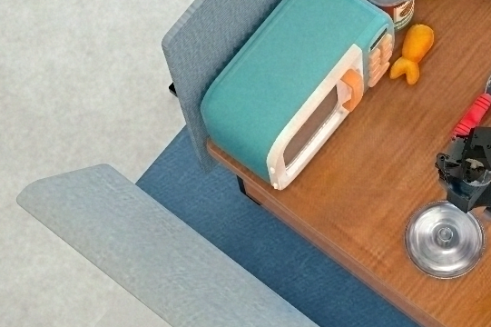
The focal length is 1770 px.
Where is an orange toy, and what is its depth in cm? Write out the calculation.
Location: (417, 35)
Edge pixels: (404, 73), (424, 25)
Size in the image = sqrt((424 - 404)**2 + (73 - 25)**2) = 52 px
Real size ~ 6.3 cm
Distance = focal length * real size / size in the image = 1770 * 6.3 / 52 = 214.4 cm
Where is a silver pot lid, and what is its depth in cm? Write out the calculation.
Location: (435, 231)
Edge pixels: (404, 239), (485, 239)
Size in the image = 485 - 404 = 81 px
Real size ~ 9.5 cm
Distance = focal length * real size / size in the image = 1770 * 9.5 / 81 = 207.6 cm
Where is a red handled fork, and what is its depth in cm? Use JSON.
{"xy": [481, 104], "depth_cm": 211.4}
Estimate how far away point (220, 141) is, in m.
2.066
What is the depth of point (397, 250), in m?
2.072
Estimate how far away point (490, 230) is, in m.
2.074
